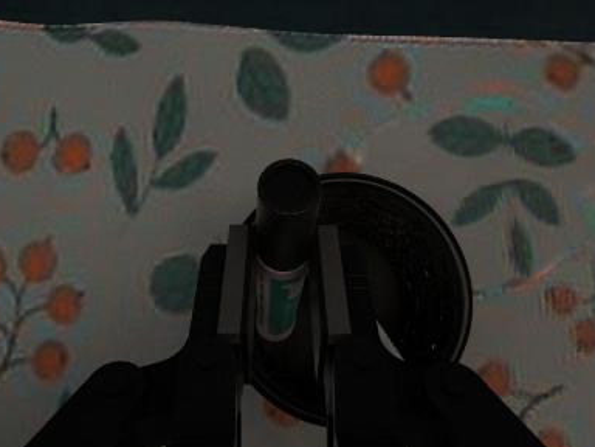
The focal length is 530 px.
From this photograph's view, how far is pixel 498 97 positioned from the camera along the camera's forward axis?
0.303 m

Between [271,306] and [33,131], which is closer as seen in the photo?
[271,306]

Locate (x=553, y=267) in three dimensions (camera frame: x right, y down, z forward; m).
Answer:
(0.137, 0.024, 0.288)

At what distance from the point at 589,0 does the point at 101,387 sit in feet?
1.114

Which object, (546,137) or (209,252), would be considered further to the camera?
(546,137)

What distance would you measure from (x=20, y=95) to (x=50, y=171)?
0.159ft

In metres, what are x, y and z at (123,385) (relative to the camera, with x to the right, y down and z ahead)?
(-0.034, 0.032, 0.103)

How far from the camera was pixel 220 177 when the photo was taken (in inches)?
11.41

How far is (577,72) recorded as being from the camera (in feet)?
1.008

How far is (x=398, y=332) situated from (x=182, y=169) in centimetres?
14.4

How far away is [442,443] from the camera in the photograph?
0.111 meters

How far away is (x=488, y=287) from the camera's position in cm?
28.5

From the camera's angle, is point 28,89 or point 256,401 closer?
point 256,401

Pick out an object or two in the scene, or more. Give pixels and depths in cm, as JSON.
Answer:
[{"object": "white teal marker", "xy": [273, 326], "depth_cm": 21.1}]

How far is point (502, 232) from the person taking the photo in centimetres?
29.0

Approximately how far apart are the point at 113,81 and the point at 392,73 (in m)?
0.159

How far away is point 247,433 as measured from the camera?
0.268 metres

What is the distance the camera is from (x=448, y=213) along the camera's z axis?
29.1 cm
